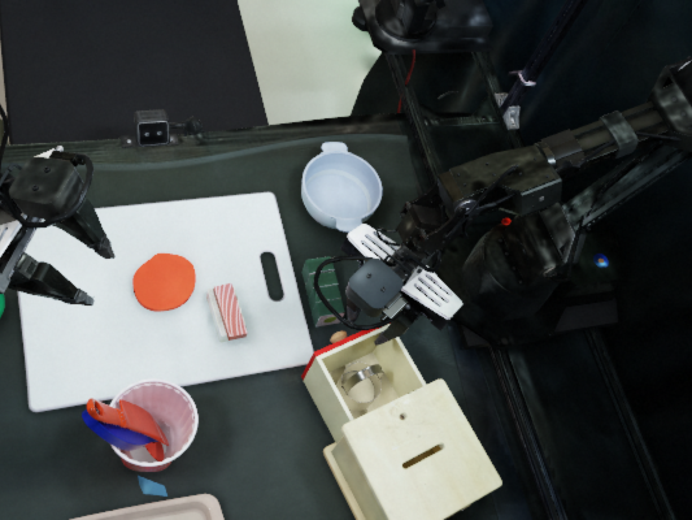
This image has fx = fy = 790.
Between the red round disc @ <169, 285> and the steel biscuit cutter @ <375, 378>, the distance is 305 millimetres.
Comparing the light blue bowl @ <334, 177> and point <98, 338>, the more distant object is the light blue bowl @ <334, 177>.
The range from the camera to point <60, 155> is 695 millimetres.
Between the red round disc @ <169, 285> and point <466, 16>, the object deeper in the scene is point <466, 16>.
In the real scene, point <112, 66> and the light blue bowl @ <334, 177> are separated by 479 millimetres, point to point.
